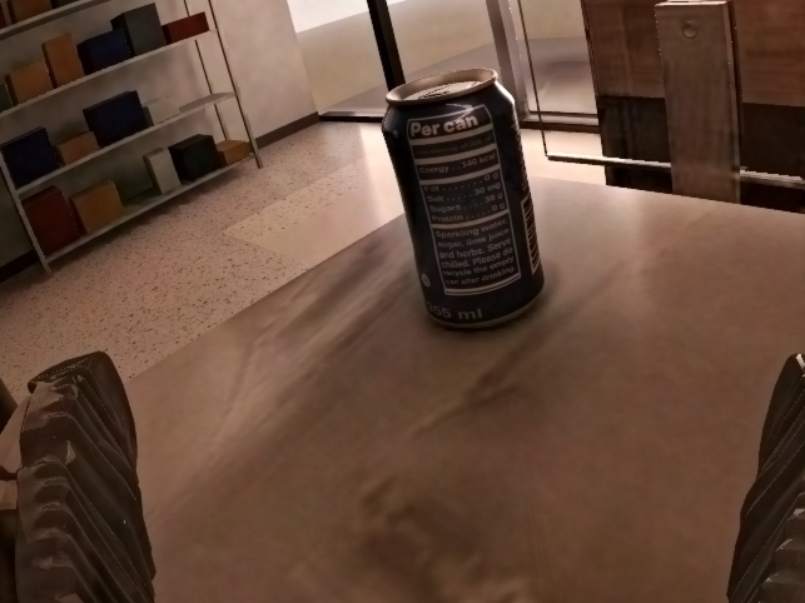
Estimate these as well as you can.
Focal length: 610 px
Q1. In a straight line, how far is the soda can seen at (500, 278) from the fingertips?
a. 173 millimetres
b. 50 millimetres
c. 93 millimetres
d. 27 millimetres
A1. a

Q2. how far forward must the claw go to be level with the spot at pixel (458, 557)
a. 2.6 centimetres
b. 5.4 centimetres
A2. a

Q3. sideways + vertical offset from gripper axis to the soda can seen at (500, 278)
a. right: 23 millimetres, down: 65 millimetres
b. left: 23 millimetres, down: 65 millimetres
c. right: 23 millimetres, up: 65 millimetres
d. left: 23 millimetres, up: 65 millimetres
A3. a

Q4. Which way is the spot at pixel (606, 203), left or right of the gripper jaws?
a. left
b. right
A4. b

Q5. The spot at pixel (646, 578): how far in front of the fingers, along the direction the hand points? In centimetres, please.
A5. 0.6 centimetres

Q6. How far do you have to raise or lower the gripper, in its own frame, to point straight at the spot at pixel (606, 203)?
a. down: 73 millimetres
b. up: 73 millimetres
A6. a

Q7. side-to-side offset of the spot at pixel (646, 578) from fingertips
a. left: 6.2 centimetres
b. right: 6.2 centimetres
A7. b

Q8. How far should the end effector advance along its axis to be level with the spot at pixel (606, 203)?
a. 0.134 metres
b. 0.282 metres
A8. b

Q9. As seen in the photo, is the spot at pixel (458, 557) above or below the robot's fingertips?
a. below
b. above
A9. a

